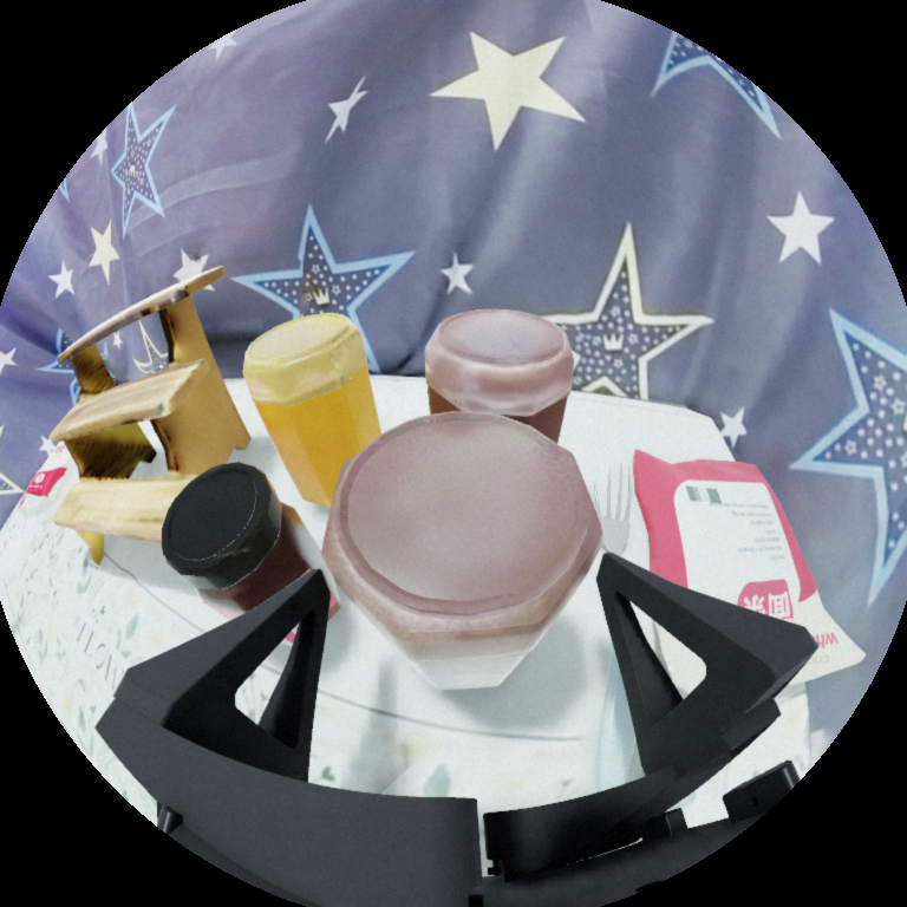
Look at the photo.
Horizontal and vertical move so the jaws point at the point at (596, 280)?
Translate 0.122 m to the right and 0.122 m up.
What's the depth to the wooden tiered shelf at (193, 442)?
About 0.181 m.
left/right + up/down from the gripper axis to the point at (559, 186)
The in-plane displacement from the gripper axis to the point at (559, 186) amounts to 0.079 m to the right and 0.192 m up.
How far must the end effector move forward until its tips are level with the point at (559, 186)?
Roughly 0.161 m.
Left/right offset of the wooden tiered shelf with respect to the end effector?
From here, 0.185 m to the left.
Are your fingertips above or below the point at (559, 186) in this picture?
The fingertips appear below the point at (559, 186) in the picture.
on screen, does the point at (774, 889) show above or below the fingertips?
In the camera image, the point at (774, 889) is below the fingertips.
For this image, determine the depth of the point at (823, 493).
It's roughly 0.120 m from the lens.
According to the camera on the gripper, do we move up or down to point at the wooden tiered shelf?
The answer is up.
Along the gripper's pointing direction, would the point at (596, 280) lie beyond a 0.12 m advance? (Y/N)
Y
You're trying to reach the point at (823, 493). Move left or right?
Going by the photo, right.
